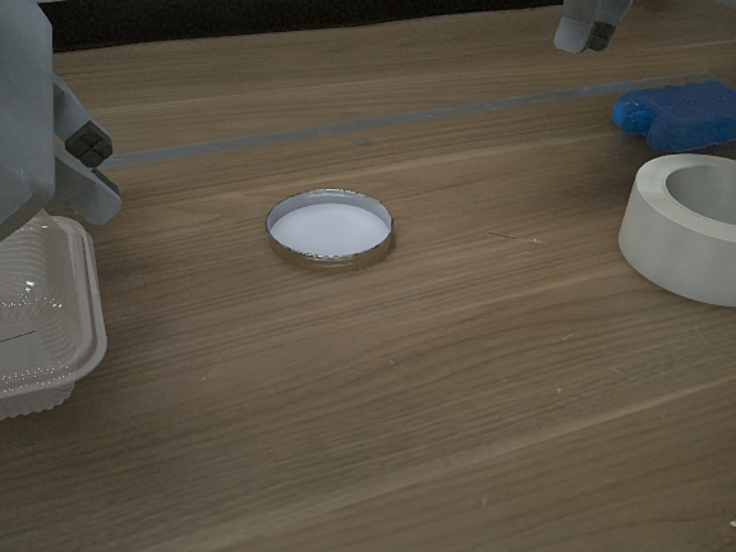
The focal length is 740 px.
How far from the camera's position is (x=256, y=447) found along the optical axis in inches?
14.22

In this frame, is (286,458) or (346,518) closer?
(346,518)

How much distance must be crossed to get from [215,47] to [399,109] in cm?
23.2

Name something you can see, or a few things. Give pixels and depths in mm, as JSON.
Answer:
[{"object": "jar lid", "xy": [326, 239], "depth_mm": 503}]

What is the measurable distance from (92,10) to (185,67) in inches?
4.96

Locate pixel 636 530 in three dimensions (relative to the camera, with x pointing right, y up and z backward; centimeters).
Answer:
(12.2, -11.6, -33.2)

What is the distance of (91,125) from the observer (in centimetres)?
38.0

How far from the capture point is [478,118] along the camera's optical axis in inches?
26.61

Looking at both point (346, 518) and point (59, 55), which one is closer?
point (346, 518)

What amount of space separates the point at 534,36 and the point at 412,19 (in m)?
0.148

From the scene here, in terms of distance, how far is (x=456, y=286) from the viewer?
18.54 inches

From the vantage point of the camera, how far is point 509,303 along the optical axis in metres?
0.460

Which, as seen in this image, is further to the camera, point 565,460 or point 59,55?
point 59,55

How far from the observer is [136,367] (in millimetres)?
402

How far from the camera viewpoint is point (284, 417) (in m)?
0.378

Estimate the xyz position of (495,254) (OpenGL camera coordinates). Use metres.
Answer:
(0.087, 0.014, -0.502)

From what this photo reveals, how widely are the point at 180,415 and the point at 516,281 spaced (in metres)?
0.228

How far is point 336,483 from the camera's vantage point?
1.136ft
